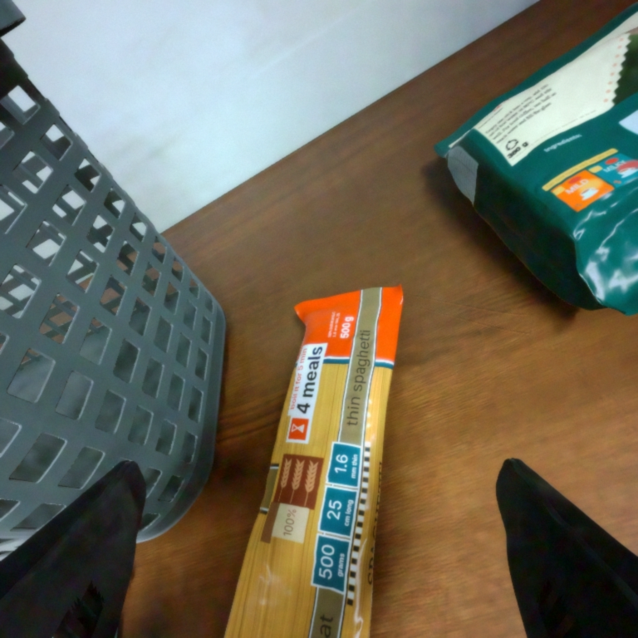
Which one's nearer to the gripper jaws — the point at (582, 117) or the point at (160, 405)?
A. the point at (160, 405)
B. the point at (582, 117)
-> A
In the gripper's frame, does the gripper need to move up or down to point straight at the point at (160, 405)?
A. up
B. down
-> B
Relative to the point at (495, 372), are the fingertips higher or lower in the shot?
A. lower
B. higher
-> A
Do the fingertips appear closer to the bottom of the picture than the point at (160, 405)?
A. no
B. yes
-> B
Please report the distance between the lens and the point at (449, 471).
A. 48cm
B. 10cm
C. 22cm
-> C
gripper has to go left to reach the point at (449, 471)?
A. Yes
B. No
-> B
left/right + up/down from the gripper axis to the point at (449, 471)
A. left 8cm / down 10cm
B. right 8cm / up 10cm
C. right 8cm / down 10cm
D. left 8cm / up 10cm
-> C
